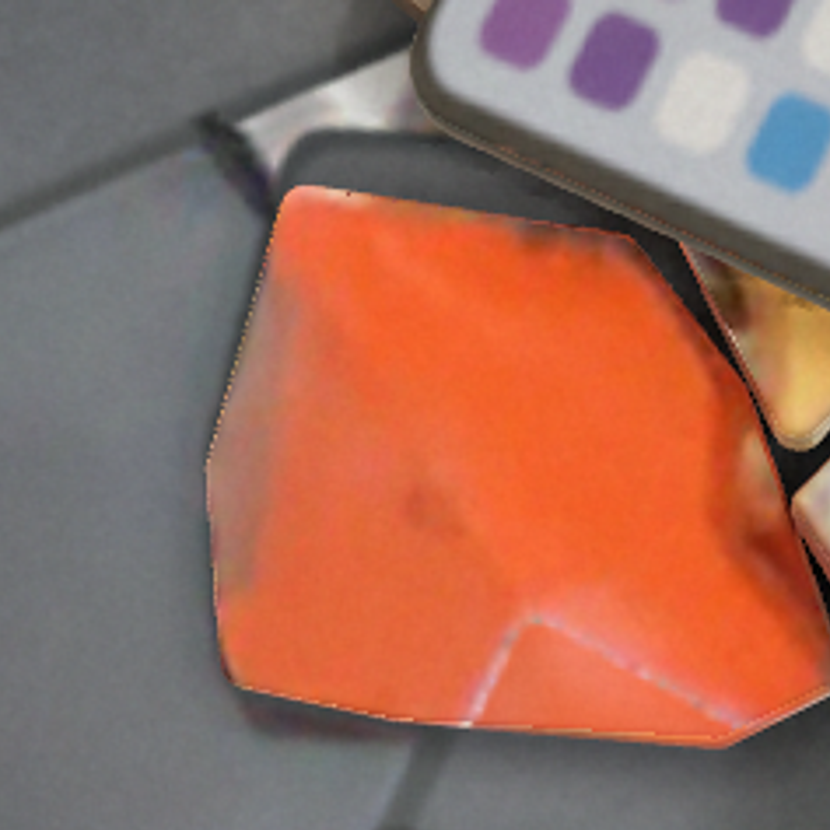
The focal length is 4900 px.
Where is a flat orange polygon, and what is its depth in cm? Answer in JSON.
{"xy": [457, 418], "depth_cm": 71.4}
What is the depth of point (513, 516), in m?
0.711
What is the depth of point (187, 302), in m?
0.726
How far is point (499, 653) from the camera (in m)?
0.709
